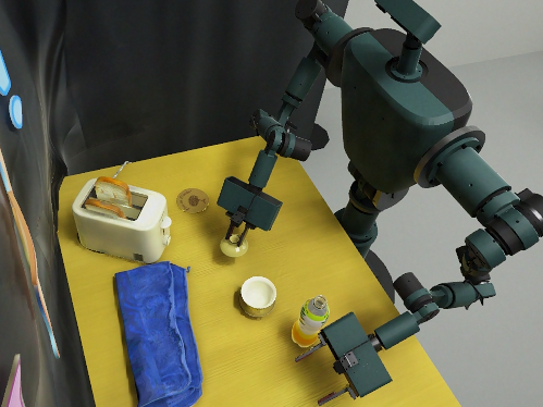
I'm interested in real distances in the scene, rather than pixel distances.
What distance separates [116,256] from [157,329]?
26.1 centimetres

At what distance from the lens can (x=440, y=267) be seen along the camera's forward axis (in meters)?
2.256

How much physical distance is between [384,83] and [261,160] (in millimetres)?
324

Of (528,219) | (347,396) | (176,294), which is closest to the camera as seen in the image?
(528,219)

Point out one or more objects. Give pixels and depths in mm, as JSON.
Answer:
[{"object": "teacup lid", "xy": [225, 246], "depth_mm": 1164}, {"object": "brown bread slice", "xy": [114, 211], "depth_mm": 1044}, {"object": "brown coaster", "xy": [198, 197], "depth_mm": 1358}, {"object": "cream toaster", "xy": [144, 238], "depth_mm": 1095}, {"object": "blue towel", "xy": [156, 335], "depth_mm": 1032}]

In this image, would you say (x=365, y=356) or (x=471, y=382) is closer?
(x=365, y=356)

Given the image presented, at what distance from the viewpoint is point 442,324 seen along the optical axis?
6.719 feet

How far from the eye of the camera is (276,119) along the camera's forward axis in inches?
52.62

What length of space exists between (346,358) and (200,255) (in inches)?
20.18

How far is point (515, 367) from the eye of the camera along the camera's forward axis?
196.6cm

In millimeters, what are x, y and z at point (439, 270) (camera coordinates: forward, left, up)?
(2242, -845, -337)

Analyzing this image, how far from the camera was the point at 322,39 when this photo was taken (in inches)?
46.46

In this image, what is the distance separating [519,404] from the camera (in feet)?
6.109

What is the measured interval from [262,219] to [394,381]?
0.511 metres

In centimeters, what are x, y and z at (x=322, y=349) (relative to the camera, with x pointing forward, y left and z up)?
(111.1, -12.8, -36.7)

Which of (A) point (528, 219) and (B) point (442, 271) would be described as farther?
(B) point (442, 271)

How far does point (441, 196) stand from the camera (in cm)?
258.2

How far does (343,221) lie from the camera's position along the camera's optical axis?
4.682 feet
